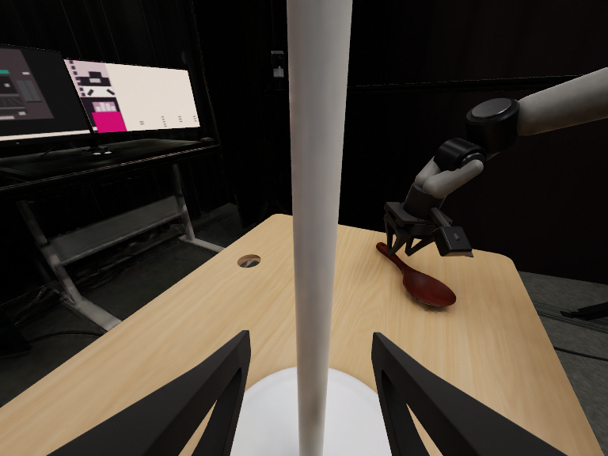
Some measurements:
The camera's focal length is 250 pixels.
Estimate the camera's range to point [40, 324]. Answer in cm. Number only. 117.6
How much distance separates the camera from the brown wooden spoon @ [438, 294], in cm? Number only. 42.2
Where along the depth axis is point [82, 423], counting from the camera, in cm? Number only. 26.7
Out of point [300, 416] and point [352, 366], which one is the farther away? point [352, 366]
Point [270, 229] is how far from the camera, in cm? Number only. 66.4
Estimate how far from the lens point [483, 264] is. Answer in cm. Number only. 50.9
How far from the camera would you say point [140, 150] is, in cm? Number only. 118.9
